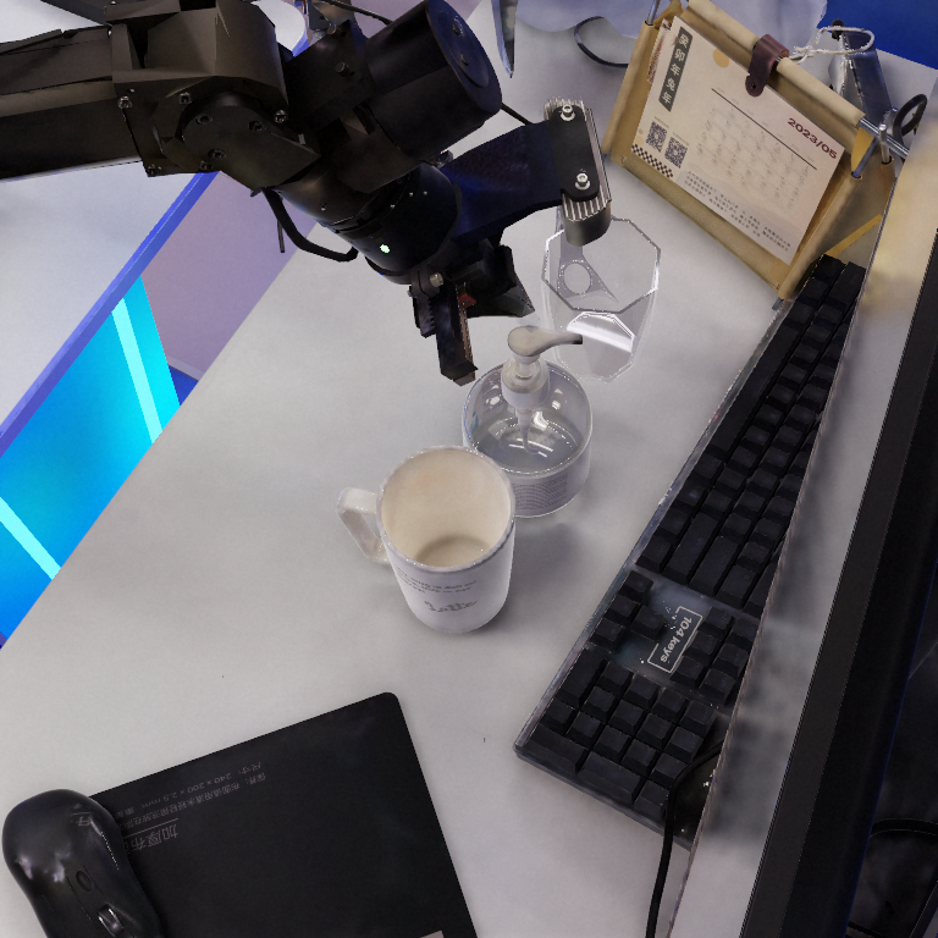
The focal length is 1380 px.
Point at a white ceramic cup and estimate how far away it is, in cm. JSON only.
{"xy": [425, 530], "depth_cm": 91.8}
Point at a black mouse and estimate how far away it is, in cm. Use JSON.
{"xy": [87, 861], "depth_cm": 81.4}
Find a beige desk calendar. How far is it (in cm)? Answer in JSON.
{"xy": [739, 95], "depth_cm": 96.0}
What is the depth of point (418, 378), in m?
1.005
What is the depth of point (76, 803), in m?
0.838
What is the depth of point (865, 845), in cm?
49.8
